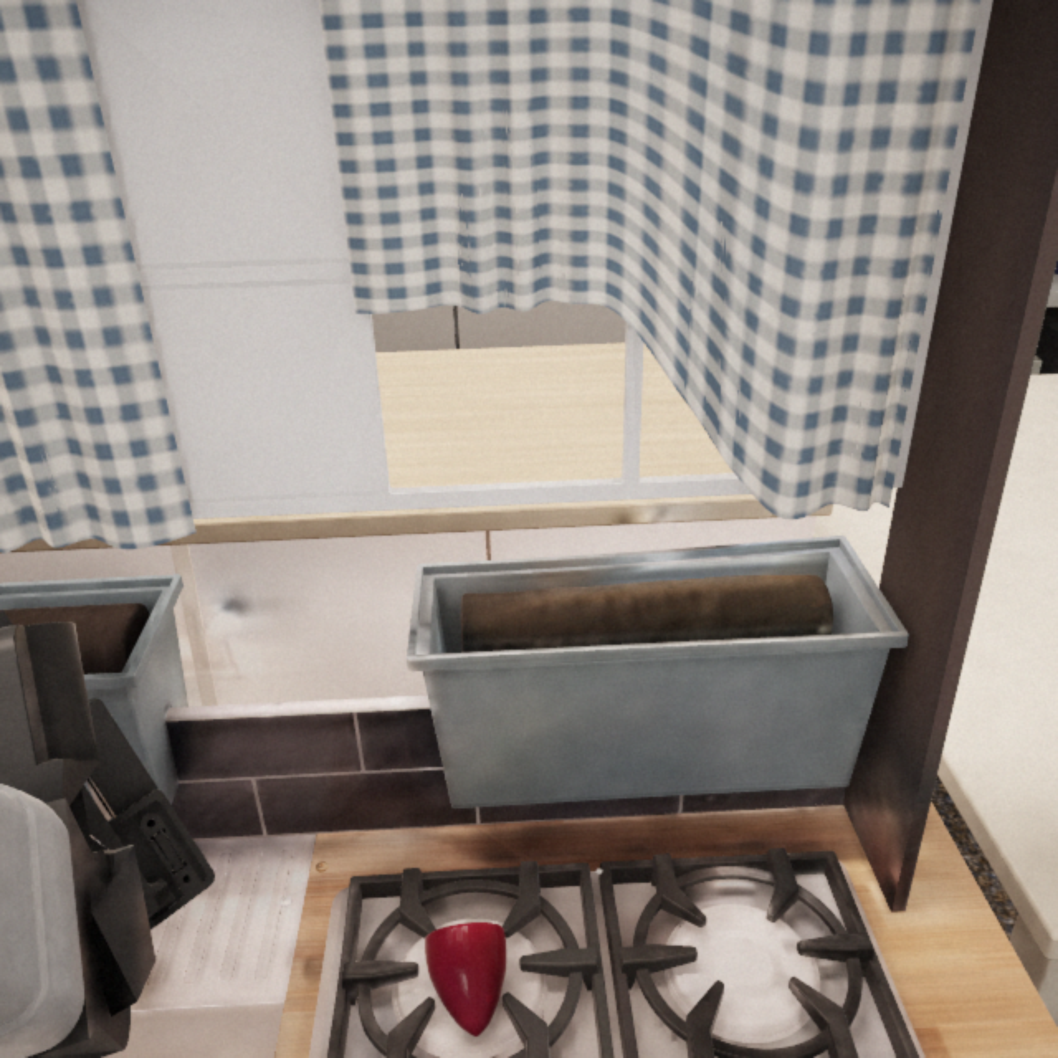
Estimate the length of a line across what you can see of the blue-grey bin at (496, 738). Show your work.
Real size ~ 24.1 cm
Edge pixels: (426, 689), (887, 658)
Size in the image = sqrt((887 - 426)**2 + (689 - 658)**2) = 462 px
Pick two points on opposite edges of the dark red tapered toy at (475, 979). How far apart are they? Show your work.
Real size ~ 3.6 cm
Edge pixels: (429, 979), (504, 979)
Size in the image = 504 - 429 = 75 px
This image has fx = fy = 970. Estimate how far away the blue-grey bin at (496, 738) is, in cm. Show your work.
Depth = focal length * real size / size in the image = 970 * 24.1 / 462 = 50.6 cm
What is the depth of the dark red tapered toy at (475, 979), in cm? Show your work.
Depth = focal length * real size / size in the image = 970 * 3.6 / 75 = 46.6 cm
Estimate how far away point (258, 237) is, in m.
0.422
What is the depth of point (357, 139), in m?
0.395
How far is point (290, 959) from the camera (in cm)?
52.3
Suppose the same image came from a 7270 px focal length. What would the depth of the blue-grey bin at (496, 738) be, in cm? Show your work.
Depth = focal length * real size / size in the image = 7270 * 24.1 / 462 = 379.2 cm
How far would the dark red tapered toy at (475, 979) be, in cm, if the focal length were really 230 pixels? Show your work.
Depth = focal length * real size / size in the image = 230 * 3.6 / 75 = 11.0 cm
